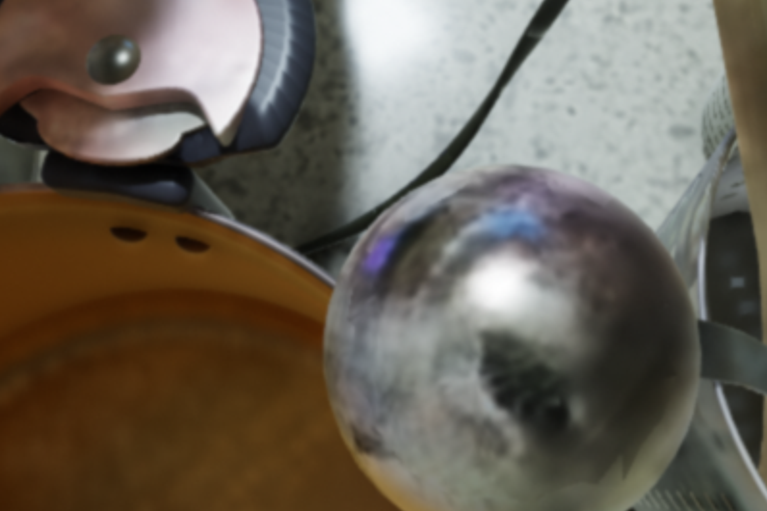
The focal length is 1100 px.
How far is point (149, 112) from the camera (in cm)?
23.2
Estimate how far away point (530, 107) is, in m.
0.385
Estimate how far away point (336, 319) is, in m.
0.161
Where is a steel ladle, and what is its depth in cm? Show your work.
Pixel: (527, 413)
Edge pixels: (476, 165), (631, 507)
Size in the image = √((631 - 476)² + (507 - 165)²) = 375 px
True size ≈ 5.3 cm
Depth = focal length × true size / size in the image = 1100 × 5.3 / 375 = 15.5 cm
